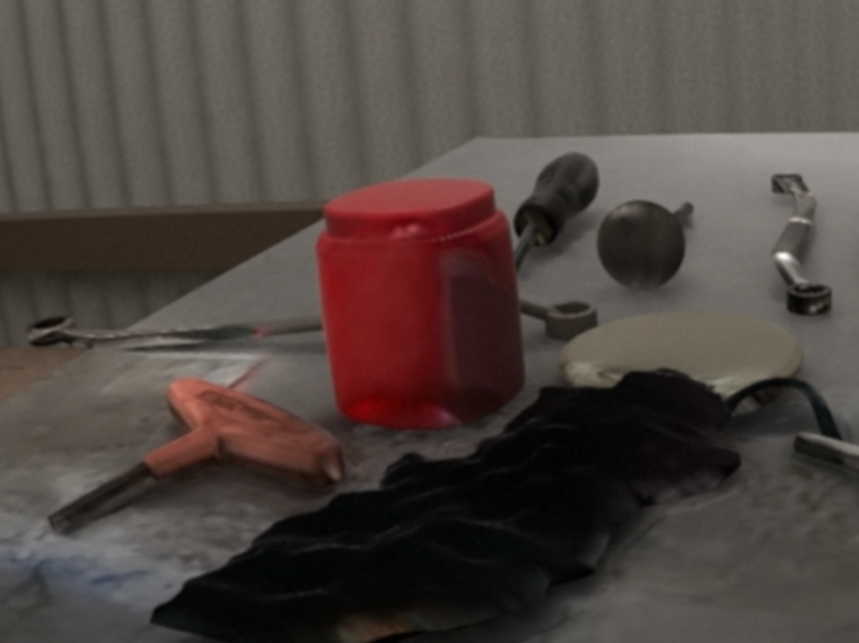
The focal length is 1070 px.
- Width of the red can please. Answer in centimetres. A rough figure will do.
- 7cm.
